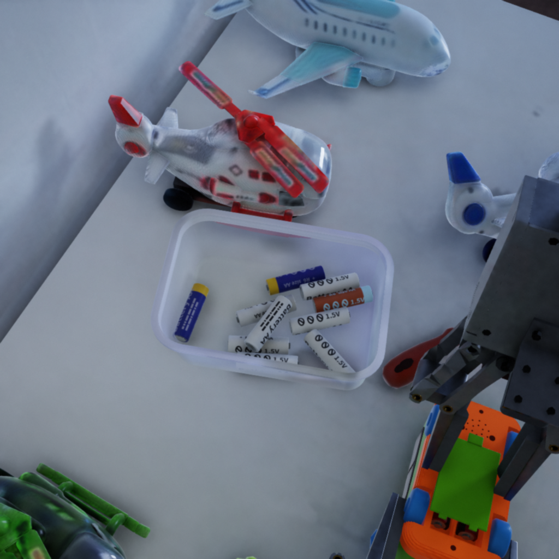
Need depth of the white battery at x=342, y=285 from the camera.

632 millimeters.

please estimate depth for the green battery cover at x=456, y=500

473 millimeters.

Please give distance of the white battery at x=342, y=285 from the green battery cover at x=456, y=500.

215 millimeters.

